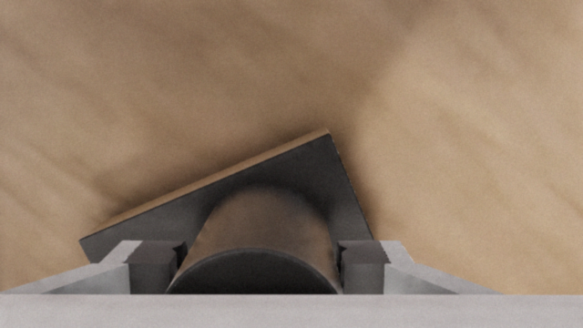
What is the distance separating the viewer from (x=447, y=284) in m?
0.086

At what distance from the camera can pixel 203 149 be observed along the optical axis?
152 mm

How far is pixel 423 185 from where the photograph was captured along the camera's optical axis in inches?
6.04

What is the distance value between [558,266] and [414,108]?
0.072m

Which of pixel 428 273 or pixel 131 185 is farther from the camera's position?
pixel 131 185

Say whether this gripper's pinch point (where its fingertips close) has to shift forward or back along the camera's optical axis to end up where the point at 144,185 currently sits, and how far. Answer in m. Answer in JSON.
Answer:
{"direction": "forward", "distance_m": 0.035}

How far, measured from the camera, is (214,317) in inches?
2.25

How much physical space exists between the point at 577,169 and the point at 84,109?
0.156 m

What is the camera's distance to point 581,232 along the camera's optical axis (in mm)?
156

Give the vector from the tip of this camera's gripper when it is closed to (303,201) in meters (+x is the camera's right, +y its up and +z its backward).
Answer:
(0.010, 0.016, -0.008)

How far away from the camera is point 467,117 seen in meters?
0.150

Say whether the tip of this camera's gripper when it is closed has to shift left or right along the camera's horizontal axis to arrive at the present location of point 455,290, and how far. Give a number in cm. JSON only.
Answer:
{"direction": "right", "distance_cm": 3.5}

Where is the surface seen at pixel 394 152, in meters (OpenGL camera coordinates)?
(0.033, 0.004, -0.152)

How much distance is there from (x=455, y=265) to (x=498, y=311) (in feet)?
0.345

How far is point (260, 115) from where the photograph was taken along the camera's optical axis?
150 mm

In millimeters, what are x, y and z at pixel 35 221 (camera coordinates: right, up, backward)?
(-83, -19, -156)

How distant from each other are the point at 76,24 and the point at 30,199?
58 mm

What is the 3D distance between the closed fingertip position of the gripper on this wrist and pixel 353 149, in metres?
0.052

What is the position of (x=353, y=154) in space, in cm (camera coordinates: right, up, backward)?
(2.0, 0.3, -15.2)

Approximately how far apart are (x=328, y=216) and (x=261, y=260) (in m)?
0.054

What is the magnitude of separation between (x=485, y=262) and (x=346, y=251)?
75 millimetres

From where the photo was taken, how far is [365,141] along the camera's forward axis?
0.496 feet

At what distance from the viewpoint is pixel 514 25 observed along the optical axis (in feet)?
0.475

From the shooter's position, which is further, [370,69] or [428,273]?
[370,69]
